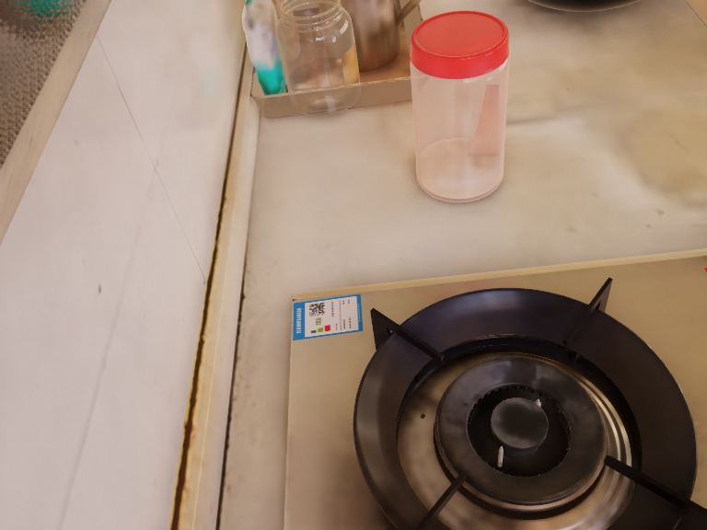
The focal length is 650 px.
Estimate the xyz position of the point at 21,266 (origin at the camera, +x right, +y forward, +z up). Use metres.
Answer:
(-0.163, 0.318, -0.001)

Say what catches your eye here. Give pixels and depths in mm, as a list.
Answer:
- black pot support [656, 442]: 469 mm
- burner ring [540, 382]: 521 mm
- red lidded plastic jar [455, 166]: 690 mm

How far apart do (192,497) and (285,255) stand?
29.8 cm

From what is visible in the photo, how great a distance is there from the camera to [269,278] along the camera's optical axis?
0.687 m

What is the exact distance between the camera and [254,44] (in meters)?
0.847

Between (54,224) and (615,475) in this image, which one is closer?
(54,224)

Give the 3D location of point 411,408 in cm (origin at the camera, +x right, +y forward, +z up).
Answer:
(4.9, 54.8, -12.1)

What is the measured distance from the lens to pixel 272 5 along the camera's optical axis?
862mm

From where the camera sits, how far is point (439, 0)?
3.479 ft

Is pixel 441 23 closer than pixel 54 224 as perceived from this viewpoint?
No

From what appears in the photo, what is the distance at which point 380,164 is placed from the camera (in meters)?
0.793

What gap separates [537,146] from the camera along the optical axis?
0.779m

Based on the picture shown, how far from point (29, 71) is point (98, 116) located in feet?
0.957

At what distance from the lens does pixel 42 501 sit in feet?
1.030

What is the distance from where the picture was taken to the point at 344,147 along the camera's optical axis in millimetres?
825

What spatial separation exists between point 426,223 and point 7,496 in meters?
0.509

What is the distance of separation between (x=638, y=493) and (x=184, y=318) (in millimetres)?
373

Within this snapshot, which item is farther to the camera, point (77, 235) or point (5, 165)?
point (77, 235)
